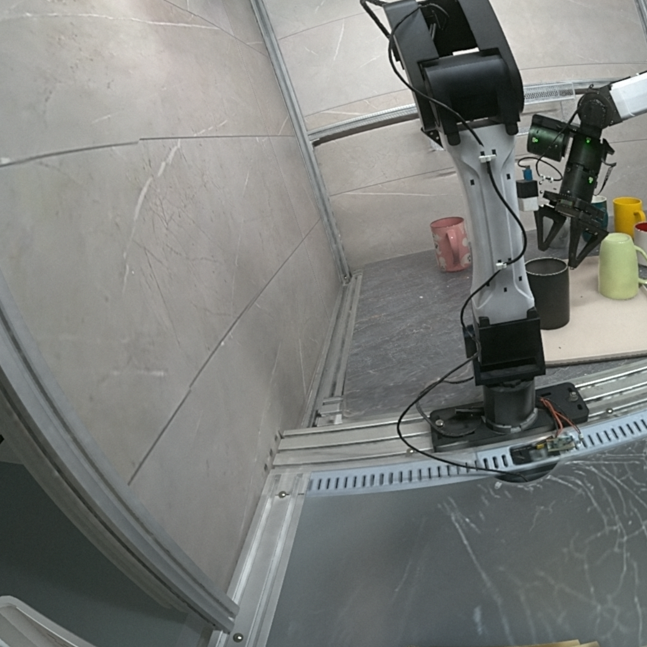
**Question:** Of the light green mug near column 625, row 281 and the pink mug near column 453, row 243, which sits deeper in the scene?
A. the light green mug
B. the pink mug
**Answer:** B.

**Question:** Can you tell me whether the point at column 507, row 412 or the point at column 319, row 145 is closer to the camera?
A. the point at column 319, row 145
B. the point at column 507, row 412
**Answer:** B.

**Question:** What is the distance between the pink mug near column 453, row 243 and the light green mug near column 625, row 281, measured point to point?
A. 39 centimeters
B. 21 centimeters
**Answer:** A.

**Question:** Quick one: depth of the point at column 522, row 115?
A. 503 centimeters
B. 285 centimeters
C. 161 centimeters
D. 91 centimeters
**Answer:** D.

**Question:** what is distance of the point at column 608, row 93 to the camera
A. 38 centimeters
B. 8 centimeters
C. 13 centimeters
D. 22 centimeters
**Answer:** A.

